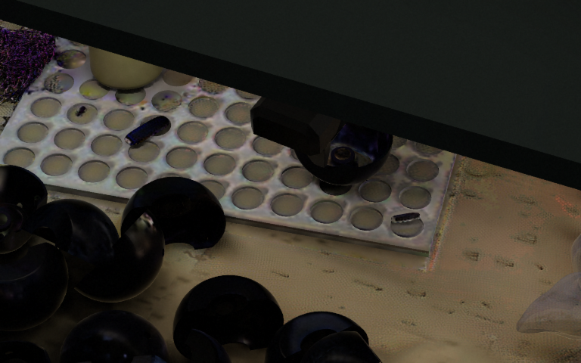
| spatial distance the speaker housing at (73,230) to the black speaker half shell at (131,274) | 0.06 m |
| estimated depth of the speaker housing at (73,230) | 1.30 m |
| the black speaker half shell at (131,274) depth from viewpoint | 1.30 m |
